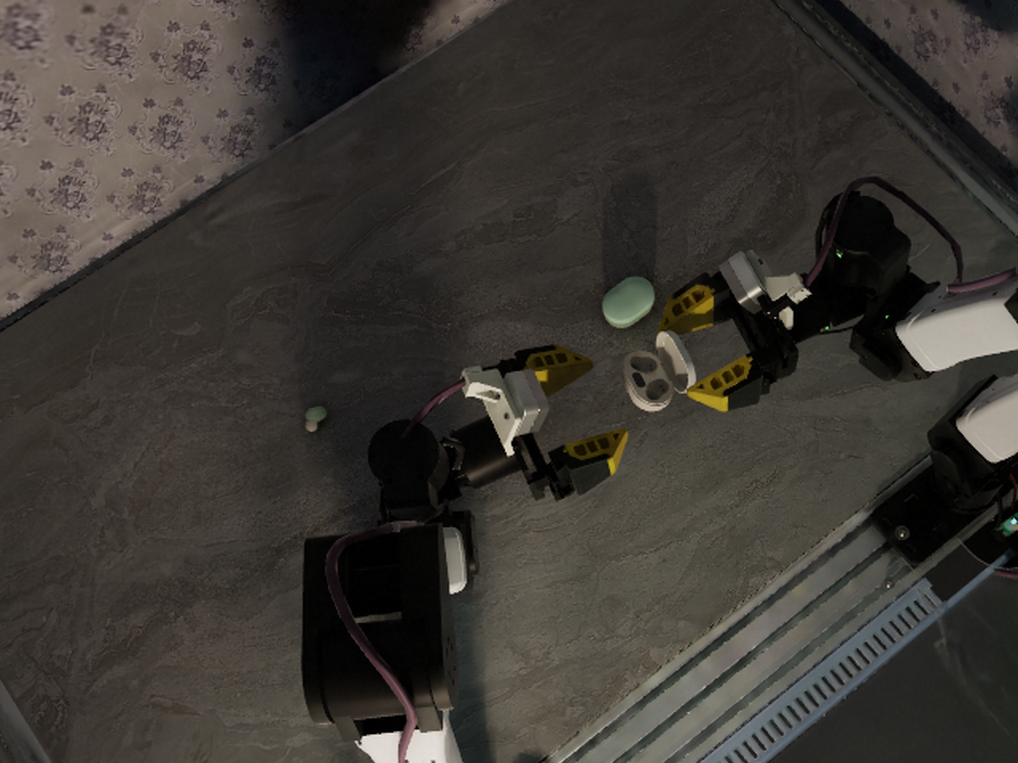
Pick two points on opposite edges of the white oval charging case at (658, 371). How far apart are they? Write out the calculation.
Real size ≈ 6.5 cm
Edges: (627, 392), (687, 353)
Size in the image = √((687 − 627)² + (392 − 353)²) = 72 px
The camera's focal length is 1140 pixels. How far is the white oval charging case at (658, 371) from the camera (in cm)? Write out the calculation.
Depth = focal length × real size ÷ size in the image = 1140 × 6.5 ÷ 72 = 102.9 cm
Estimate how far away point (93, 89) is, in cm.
108.8
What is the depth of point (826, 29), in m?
1.416
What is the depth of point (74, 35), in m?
1.032
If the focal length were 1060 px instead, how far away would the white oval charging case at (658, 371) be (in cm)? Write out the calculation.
Depth = focal length × real size ÷ size in the image = 1060 × 6.5 ÷ 72 = 95.7 cm
